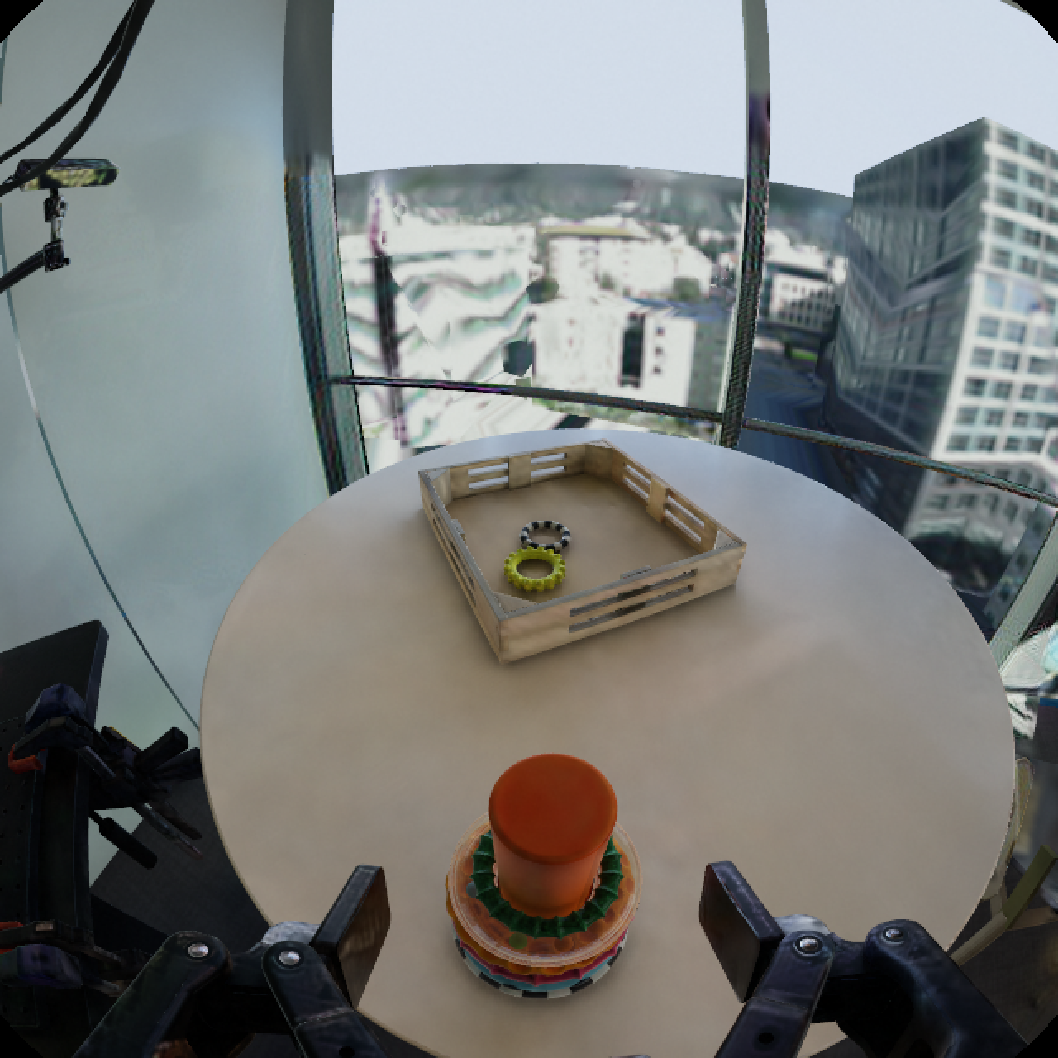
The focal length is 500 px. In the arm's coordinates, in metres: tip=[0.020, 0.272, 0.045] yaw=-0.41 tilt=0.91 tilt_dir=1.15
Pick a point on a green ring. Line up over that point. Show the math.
Green ring: pixel (567, 926)
Spot straight below the gripper: (540, 916)
Gap right in the image ≈ 0.011 m
Gap up in the image ≈ -0.005 m
Image right, in the arm's axes = (cos(yaw), sin(yaw)) = (cos(-0.41), sin(-0.41)) = (0.917, -0.399)
Image up, in the arm's axes = (-sin(yaw), cos(yaw)) = (0.399, 0.917)
Move = gap right · image right + gap up · image up = 0.011 · (0.917, -0.399) + (-0.005) · (0.399, 0.917) = (0.008, -0.009) m
New position = tip + move = (0.020, 0.272) + (0.008, -0.009) = (0.028, 0.263) m
Length of the move = √(0.008² + (-0.009)²) = 0.012 m
Lined up before the move (within 0.02 m)? 0.012 < 0.02, so yes
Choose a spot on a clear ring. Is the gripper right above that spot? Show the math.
Clear ring: pixel (629, 888)
Spot straight below the gripper: (540, 916)
Gap right in the image ≈ 0.037 m
Gap up in the image ≈ 0.012 m
Image right, in the arm's axes = (cos(yaw), sin(yaw)) = (cos(-0.41), sin(-0.41)) = (0.917, -0.399)
Image up, in the arm's axes = (-sin(yaw), cos(yaw)) = (0.399, 0.917)
Move = gap right · image right + gap up · image up = 0.037 · (0.917, -0.399) + 0.012 · (0.399, 0.917) = (0.039, -0.004) m
New position = tip + move = (0.020, 0.272) + (0.039, -0.004) = (0.059, 0.268) m
Length of the move = √(0.039² + (-0.004)²) = 0.039 m
Lined up (within 0.02 m)? 0.039 ≥ 0.02, so no
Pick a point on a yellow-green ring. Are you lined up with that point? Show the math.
Yellow-green ring: pixel (513, 577)
Spot straight below the gripper: (540, 916)
Gap right in the image ≈ -0.019 m
Gap up in the image ≈ 0.357 m
Image right, in the arm's axes = (cos(yaw), sin(yaw)) = (cos(-0.41), sin(-0.41)) = (0.917, -0.399)
Image up, in the arm's axes = (-sin(yaw), cos(yaw)) = (0.399, 0.917)
Move = gap right · image right + gap up · image up = -0.019 · (0.917, -0.399) + 0.357 · (0.399, 0.917) = (0.125, 0.335) m
New position = tip + move = (0.020, 0.272) + (0.125, 0.335) = (0.145, 0.607) m
Length of the move = √(0.125² + 0.335²) = 0.358 m
Lined up (within 0.02 m)? 0.358 ≥ 0.02, so no
